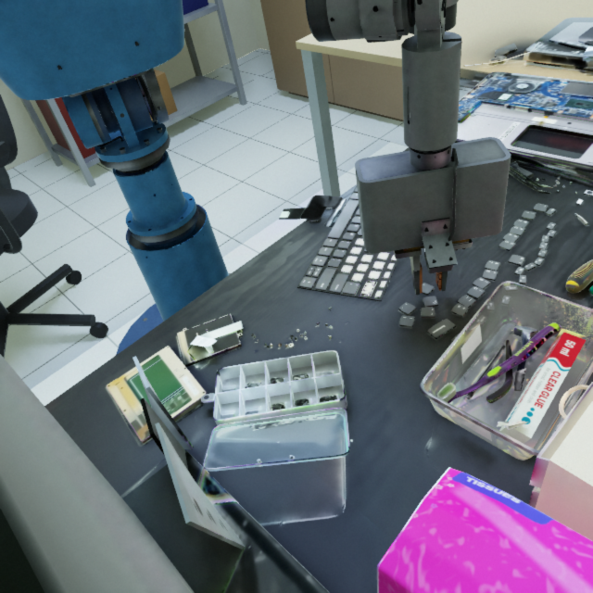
Prompt: The rectangular electronic module seen at 220,329 farther than the white red glue carton seen at 524,422 by in metres?
Response: About 0.186 m.

Prompt: Pixel 10,351 farther than pixel 291,556 by in metres?
Response: About 1.391 m.

Prompt: Pixel 41,264 farther than pixel 100,145 by in metres?
Response: About 1.271 m.

Prompt: Find the distance between the clear screw organizer box seen at 279,441 and the camera. Use metres.
Response: About 0.475 m.

Prompt: How far apart are the rectangular electronic module seen at 220,329 and the white red glue carton seen at 524,422 in real space, point to point in metres?
Response: About 0.342 m.

Prompt: i need the depth for pixel 357,154
Use metres.
Response: About 2.383 m.

Prompt: How far is pixel 150,425 from where the picture was taken in metres?
Response: About 0.392 m.

